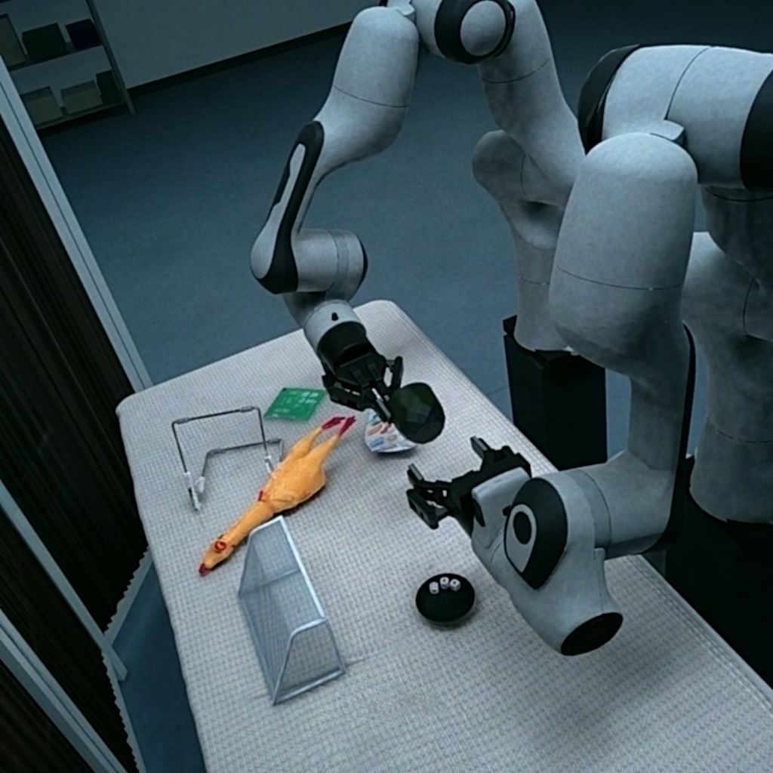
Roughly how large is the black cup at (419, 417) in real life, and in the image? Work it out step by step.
Real size ~ 8.9 cm
Edges: (400, 387), (433, 440)
Size in pixels = sqrt((433 - 400)**2 + (440 - 387)**2) = 62 px
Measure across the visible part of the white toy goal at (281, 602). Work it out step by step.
Real size ~ 22.5 cm
Edges: (257, 527), (309, 689)
Size in pixels = sqrt((309 - 257)**2 + (689 - 527)**2) = 170 px
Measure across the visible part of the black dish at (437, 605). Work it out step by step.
Real size ~ 8.2 cm
Edges: (417, 609), (474, 590)
Size in pixels = sqrt((474 - 417)**2 + (609 - 590)**2) = 60 px
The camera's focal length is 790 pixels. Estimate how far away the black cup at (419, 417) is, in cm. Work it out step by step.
Depth = focal length * real size / size in pixels = 790 * 8.9 / 62 = 113.4 cm
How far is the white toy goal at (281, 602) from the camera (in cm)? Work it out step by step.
Depth = focal length * real size / size in pixels = 790 * 22.5 / 170 = 104.6 cm
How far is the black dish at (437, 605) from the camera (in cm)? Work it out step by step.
Depth = focal length * real size / size in pixels = 790 * 8.2 / 60 = 108.0 cm
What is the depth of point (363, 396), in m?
1.17
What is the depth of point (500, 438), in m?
1.33
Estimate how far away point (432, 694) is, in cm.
98.1
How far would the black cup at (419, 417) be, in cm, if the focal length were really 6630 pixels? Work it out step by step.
Depth = focal length * real size / size in pixels = 6630 * 8.9 / 62 = 951.7 cm
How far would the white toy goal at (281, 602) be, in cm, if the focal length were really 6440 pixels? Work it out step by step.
Depth = focal length * real size / size in pixels = 6440 * 22.5 / 170 = 852.4 cm
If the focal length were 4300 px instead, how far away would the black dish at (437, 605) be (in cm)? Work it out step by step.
Depth = focal length * real size / size in pixels = 4300 * 8.2 / 60 = 587.7 cm
